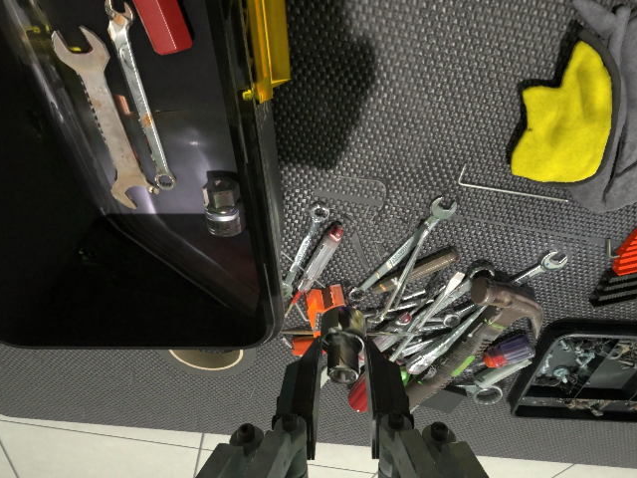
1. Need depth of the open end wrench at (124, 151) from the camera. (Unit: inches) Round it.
~11 inches.
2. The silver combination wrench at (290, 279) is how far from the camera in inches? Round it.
~14 inches.
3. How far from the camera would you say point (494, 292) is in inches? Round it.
~13 inches.
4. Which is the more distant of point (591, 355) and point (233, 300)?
Point (591, 355).
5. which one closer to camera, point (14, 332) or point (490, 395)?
Point (14, 332).
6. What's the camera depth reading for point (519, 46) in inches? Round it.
~9 inches.
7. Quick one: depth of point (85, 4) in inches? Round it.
~9 inches.
